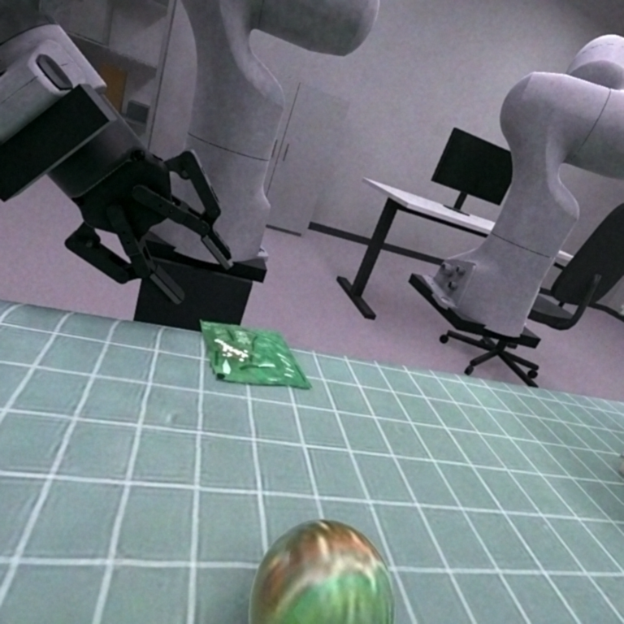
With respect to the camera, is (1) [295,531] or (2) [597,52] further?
(2) [597,52]

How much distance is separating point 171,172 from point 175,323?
0.653 feet

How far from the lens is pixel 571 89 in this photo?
2.023 feet

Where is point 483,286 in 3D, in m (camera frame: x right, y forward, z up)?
(0.284, 0.716, 0.042)

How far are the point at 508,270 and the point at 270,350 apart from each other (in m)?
0.46

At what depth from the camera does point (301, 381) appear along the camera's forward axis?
40.0 cm

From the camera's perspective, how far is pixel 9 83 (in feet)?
0.83

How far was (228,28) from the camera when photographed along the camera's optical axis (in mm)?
471

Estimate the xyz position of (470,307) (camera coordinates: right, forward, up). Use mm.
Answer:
(267, 728, 7)

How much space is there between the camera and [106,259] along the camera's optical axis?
38.1 centimetres

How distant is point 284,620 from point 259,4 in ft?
1.81

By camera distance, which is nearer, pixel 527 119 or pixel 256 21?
pixel 256 21

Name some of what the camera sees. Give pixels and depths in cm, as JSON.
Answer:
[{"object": "green packet", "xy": [231, 352], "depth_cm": 39.9}]

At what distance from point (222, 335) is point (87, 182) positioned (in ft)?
0.57

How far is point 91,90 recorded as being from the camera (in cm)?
28.1

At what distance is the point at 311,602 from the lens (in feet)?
0.53

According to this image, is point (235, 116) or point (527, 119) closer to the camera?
point (235, 116)

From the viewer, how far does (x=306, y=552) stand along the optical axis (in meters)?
0.18
